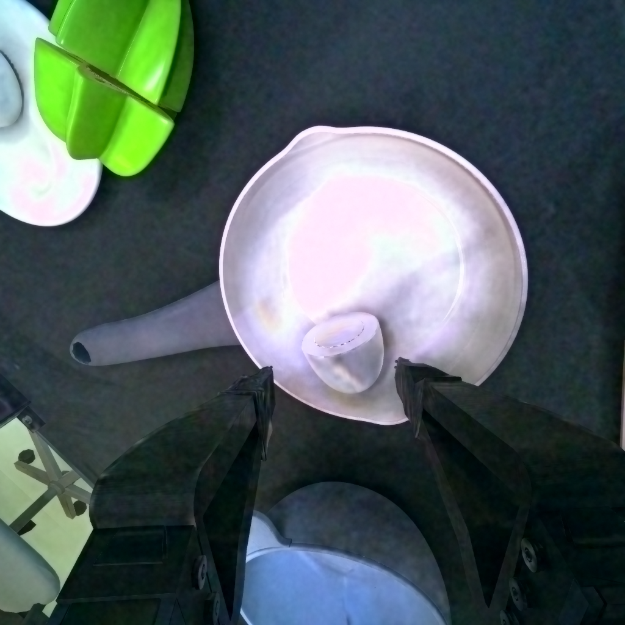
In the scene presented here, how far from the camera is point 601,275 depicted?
0.479ft

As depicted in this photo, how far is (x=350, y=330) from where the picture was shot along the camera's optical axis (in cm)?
16.1

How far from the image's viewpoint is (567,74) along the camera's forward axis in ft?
0.408

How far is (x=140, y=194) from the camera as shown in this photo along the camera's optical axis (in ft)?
0.605

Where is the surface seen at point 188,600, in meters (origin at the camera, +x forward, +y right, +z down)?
(0.063, -0.021, 0.049)

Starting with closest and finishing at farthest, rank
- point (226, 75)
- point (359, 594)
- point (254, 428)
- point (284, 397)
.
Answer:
point (254, 428)
point (226, 75)
point (284, 397)
point (359, 594)

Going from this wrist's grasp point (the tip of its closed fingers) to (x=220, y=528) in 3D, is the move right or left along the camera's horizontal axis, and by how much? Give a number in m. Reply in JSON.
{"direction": "left", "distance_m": 0.033}

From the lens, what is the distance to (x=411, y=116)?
0.141 metres

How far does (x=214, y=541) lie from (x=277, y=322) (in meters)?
0.103

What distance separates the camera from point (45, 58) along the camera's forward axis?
12.8 cm

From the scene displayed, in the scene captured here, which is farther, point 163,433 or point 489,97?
point 489,97

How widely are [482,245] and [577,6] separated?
78 millimetres

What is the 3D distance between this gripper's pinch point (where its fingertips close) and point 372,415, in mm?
34

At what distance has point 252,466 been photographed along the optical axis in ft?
0.366

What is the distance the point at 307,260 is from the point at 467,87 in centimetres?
9.0

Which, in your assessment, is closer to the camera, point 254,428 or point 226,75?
point 254,428

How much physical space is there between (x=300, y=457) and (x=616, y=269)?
7.31 inches

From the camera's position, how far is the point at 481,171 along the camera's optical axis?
142 mm

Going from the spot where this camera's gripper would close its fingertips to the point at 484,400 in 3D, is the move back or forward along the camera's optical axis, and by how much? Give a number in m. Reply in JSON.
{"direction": "back", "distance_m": 0.050}

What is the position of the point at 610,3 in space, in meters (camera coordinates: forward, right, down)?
(0.115, 0.092, -0.096)

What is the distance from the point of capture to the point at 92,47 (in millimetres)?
120

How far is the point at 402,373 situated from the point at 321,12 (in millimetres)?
134

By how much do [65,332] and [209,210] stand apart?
0.141m

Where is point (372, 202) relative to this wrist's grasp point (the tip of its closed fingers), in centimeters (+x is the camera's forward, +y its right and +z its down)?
(0.8, 1.6, -6.9)

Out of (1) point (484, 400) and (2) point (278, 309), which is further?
(2) point (278, 309)

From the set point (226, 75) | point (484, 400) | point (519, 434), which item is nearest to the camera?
point (519, 434)

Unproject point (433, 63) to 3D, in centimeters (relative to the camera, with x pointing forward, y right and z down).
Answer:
(13.3, 4.3, -8.9)
